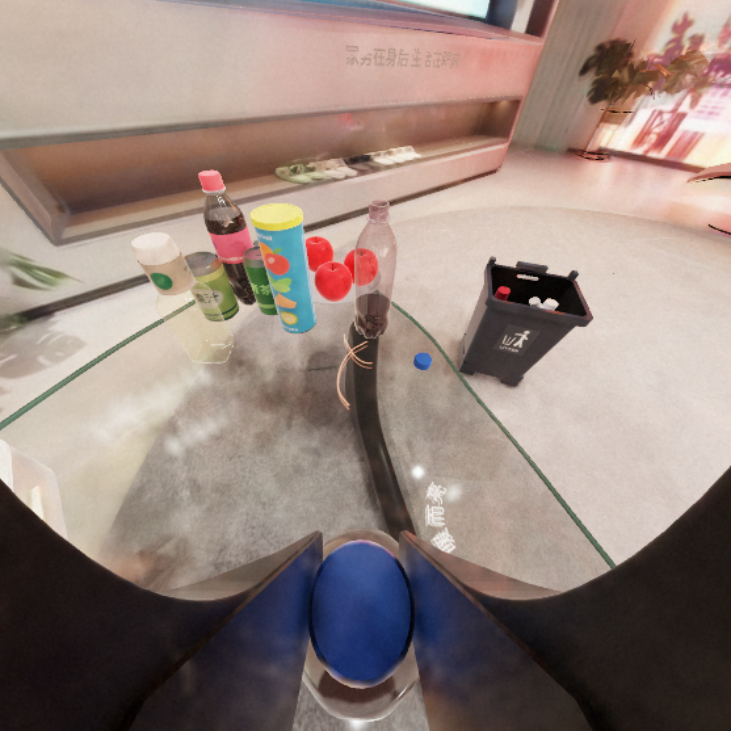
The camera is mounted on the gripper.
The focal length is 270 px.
Quick one: depth of pixel (x=206, y=259) in m? Tell me briefly.
Pixel (x=206, y=259) appears at a camera distance of 0.438 m.
What distance is the dark drink bottle seen at (x=230, y=230) from the camera at in m? Use a full sentence.
The distance between the lens and the dark drink bottle seen at (x=230, y=230) is 0.413 m.
Quick one: how much further out is the black trash bin seen at (x=501, y=344) than the red apple seen at (x=335, y=278) in m? Use a full sentence.
Taking the red apple seen at (x=335, y=278) as the reference, the black trash bin seen at (x=501, y=344) is farther away by 0.299 m.
How far does the camera sit from the blue canister seen at (x=282, y=278) in m? Use a full sentence.
Seen from the camera, the blue canister seen at (x=282, y=278) lies at a depth of 0.399 m.
From the camera's point of view, is the clear bottle seen at (x=373, y=278) or pixel (x=550, y=438) farther away? Use a full sentence.
Between pixel (x=550, y=438) and the clear bottle seen at (x=373, y=278), the object deeper in the scene is pixel (x=550, y=438).
Pixel (x=595, y=295): less than 0.8 m from camera?
No
